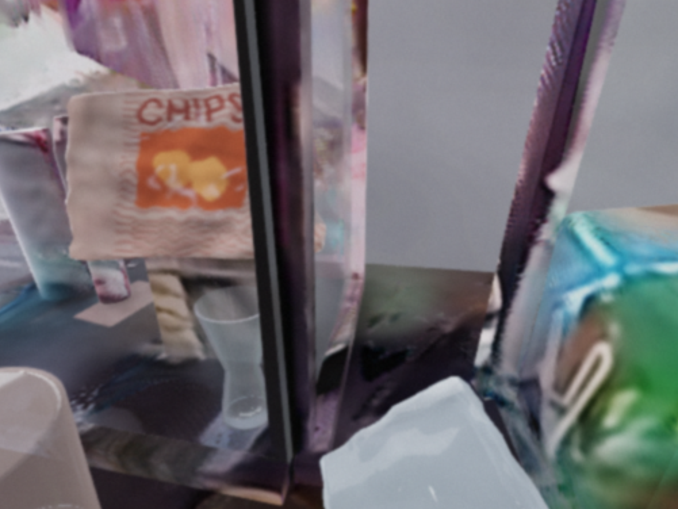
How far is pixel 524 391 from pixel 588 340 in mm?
77

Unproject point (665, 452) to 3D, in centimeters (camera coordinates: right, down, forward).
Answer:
(10.4, 6.5, 13.5)

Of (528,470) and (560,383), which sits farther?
(528,470)

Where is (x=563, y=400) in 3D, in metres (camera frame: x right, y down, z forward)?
(0.106, 0.070, 0.201)

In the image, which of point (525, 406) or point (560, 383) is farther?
point (525, 406)

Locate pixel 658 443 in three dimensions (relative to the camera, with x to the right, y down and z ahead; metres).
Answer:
(0.103, 0.062, 0.137)

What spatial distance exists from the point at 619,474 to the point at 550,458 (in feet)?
0.19

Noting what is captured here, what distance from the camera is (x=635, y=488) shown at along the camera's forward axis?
146 millimetres

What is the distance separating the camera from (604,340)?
172 millimetres

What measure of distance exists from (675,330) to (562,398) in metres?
0.08

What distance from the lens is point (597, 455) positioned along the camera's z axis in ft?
0.56

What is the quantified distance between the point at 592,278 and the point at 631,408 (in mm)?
56

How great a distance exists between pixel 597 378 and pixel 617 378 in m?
0.01

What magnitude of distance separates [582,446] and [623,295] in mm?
69

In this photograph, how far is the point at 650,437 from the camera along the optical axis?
0.461 feet

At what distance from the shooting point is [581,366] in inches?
7.41

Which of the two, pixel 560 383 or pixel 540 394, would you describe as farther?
pixel 540 394

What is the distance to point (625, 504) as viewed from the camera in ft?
0.49

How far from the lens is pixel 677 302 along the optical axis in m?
0.14

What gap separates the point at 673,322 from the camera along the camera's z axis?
136mm

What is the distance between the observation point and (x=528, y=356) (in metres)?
0.25
